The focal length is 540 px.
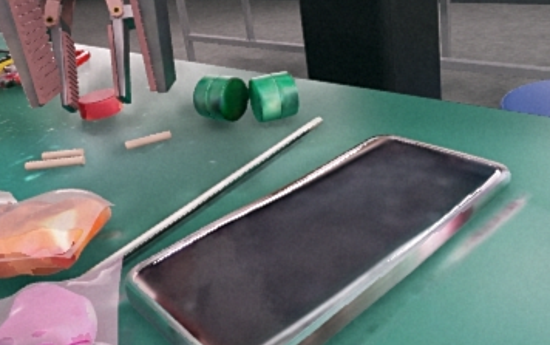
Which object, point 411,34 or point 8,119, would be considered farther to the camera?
point 411,34

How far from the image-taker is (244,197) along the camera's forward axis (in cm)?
28.2

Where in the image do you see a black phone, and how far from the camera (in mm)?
(221, 296), 200 mm

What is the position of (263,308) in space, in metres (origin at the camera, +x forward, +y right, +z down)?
(0.192, -0.004, 0.046)

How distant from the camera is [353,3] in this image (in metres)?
0.623

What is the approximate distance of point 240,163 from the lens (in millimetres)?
318

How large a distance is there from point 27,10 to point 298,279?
0.523 ft

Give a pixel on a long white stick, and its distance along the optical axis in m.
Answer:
(152, 232), 0.256 m

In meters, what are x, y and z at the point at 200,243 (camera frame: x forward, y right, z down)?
(0.230, -0.031, 0.029)

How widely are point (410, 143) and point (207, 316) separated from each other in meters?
0.153

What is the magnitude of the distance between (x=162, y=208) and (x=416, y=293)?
0.457ft

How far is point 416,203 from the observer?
9.35 inches

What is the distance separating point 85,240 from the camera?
24.0 cm

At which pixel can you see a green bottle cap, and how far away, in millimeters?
(213, 101), 362 millimeters

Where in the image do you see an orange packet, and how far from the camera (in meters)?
(27, 234), 0.230 meters

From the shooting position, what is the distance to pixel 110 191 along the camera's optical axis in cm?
31.0

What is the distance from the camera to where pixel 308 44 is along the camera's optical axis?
70.2 centimetres

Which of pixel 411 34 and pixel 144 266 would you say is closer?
pixel 144 266

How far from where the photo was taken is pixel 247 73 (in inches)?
18.90

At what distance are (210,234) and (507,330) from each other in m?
0.118

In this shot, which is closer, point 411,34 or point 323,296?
point 323,296
